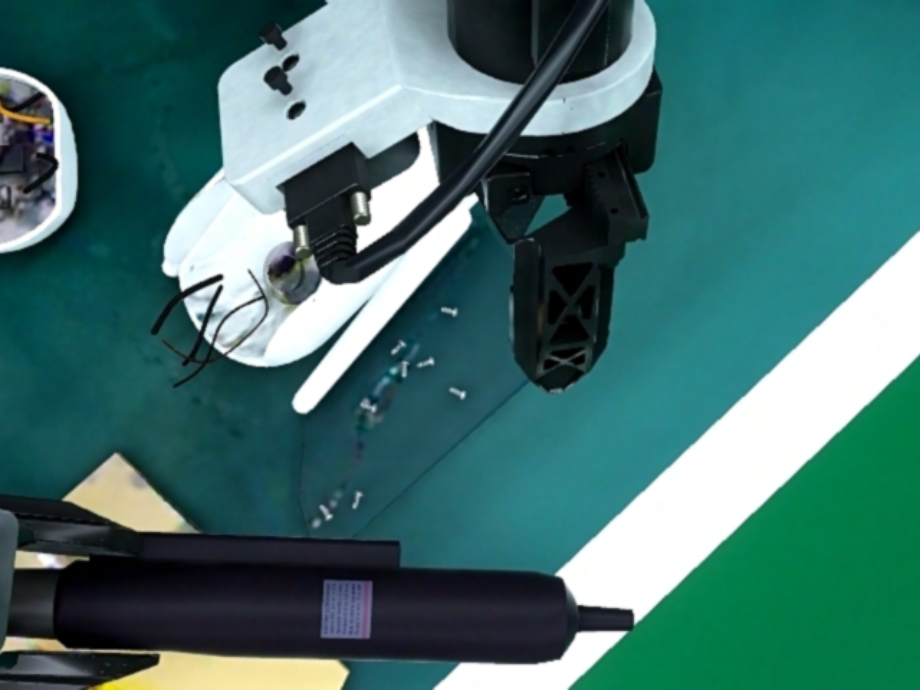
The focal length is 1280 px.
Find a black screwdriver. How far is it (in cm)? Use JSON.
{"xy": [245, 618], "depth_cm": 44.3}
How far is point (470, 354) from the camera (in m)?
0.570
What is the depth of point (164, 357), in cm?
57.6
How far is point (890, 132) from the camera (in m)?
0.578
